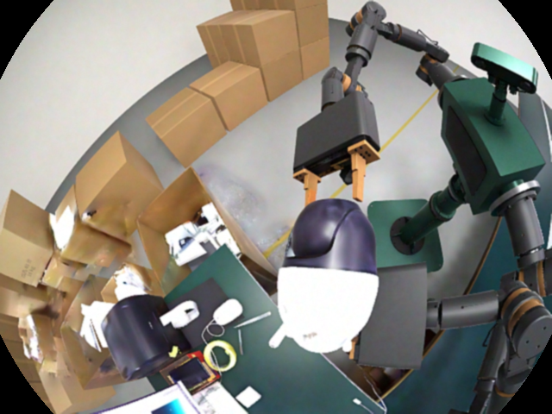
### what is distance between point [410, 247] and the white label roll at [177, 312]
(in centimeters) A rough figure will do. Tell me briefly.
About 124 cm.

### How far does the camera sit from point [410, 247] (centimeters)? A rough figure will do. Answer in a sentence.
That's 106 cm.

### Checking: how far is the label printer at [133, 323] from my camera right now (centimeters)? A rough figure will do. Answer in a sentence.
I'd estimate 45 cm.

